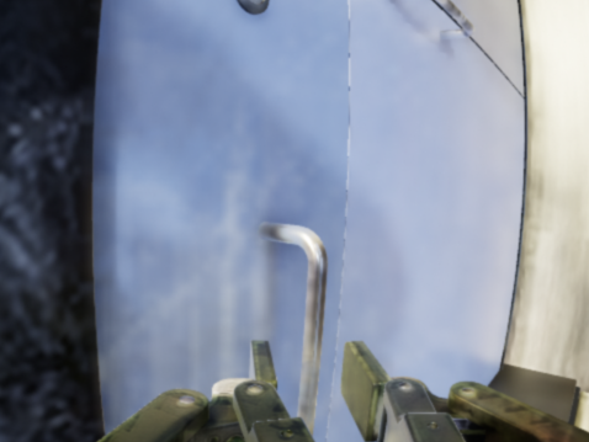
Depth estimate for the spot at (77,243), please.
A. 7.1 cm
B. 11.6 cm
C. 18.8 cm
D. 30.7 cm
B
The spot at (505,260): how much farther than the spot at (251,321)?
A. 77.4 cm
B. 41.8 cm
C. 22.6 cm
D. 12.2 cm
B
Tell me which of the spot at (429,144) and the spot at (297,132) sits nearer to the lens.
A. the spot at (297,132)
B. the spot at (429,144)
A
